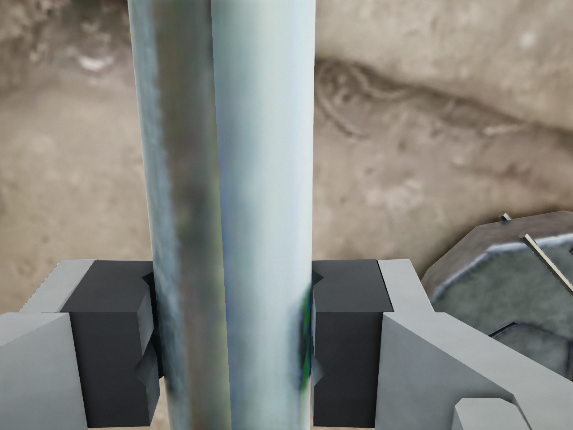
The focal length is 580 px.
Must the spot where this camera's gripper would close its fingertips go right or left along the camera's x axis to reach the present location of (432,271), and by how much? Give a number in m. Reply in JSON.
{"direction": "right", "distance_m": 0.050}

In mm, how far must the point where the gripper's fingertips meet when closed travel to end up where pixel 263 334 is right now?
19

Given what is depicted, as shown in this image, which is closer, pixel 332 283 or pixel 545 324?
pixel 332 283

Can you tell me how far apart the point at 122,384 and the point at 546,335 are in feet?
0.45

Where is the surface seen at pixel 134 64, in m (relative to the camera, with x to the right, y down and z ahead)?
(-0.018, -0.017, 0.066)

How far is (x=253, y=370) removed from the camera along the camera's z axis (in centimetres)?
7.4

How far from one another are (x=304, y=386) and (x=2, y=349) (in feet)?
0.13

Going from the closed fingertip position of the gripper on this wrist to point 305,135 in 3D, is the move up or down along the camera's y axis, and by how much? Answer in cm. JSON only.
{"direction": "up", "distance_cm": 2.2}

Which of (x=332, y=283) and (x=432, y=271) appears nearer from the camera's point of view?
(x=332, y=283)

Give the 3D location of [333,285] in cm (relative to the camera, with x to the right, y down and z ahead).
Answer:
(0.6, 0.9, 7.6)

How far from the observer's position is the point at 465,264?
0.16 metres

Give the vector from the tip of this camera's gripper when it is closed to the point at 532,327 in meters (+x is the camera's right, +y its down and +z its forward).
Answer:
(0.078, 0.019, 0.076)

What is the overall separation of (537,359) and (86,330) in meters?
0.14

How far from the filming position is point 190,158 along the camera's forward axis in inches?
2.49

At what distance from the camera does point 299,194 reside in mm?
69

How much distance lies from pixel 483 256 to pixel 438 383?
0.338 ft

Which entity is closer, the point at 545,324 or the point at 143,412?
the point at 143,412

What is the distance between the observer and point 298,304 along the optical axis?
0.07 m

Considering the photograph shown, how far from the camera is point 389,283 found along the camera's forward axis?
0.08 meters

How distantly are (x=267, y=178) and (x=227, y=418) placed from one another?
0.03 m

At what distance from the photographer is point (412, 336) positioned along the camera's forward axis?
0.07m

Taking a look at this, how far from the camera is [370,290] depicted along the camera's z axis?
0.07m

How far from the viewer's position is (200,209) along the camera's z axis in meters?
0.07

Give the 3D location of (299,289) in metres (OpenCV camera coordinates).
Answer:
(0.002, 0.010, 0.074)
